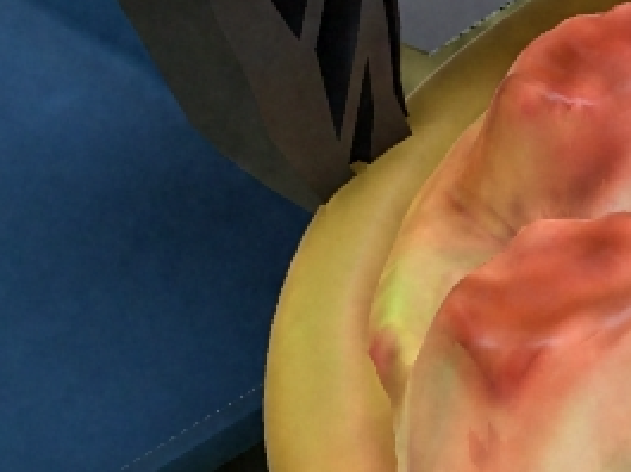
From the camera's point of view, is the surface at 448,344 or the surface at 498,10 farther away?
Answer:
The surface at 498,10 is the more distant one.
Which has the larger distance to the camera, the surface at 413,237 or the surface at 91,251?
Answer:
The farther one is the surface at 91,251.
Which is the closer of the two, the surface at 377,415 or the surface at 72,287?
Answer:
That's the surface at 377,415.
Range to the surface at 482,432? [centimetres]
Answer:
29.1 centimeters.
